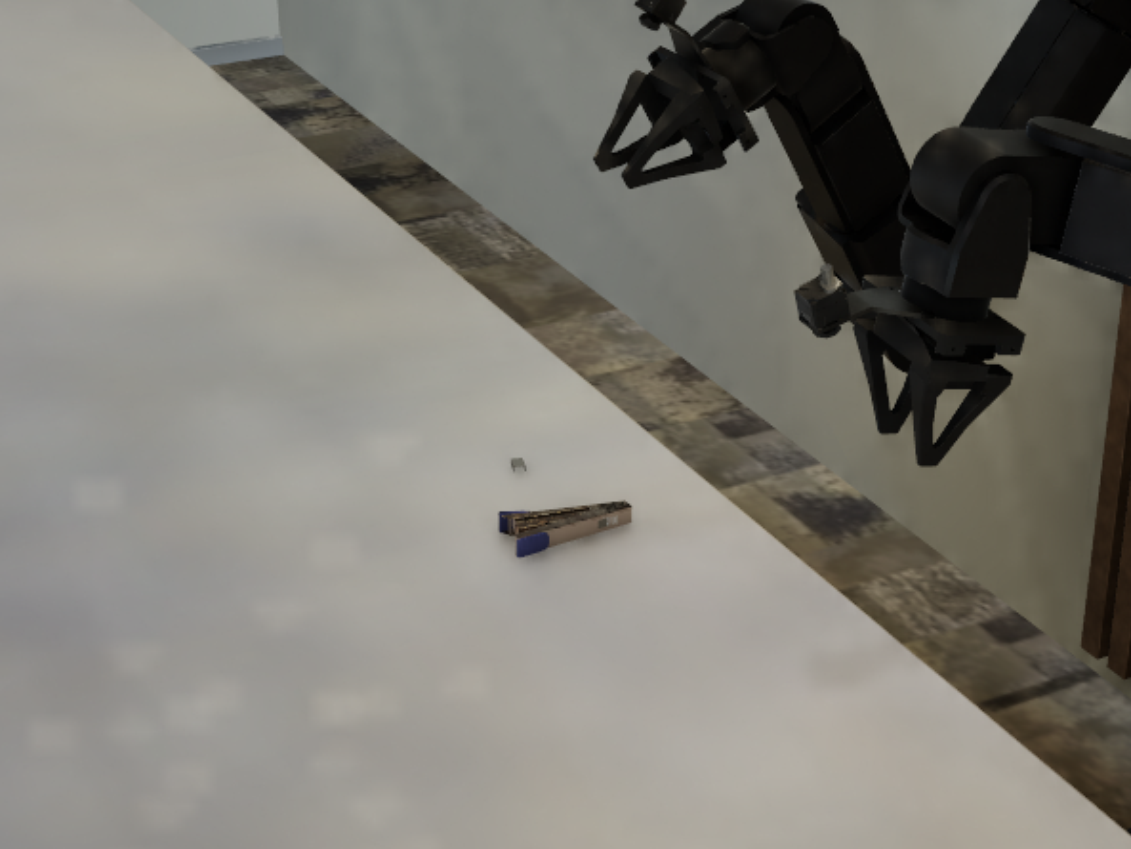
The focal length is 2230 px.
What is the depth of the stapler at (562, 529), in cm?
154.2
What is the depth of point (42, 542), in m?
1.521
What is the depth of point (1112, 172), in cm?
135.7
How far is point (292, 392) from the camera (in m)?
1.729
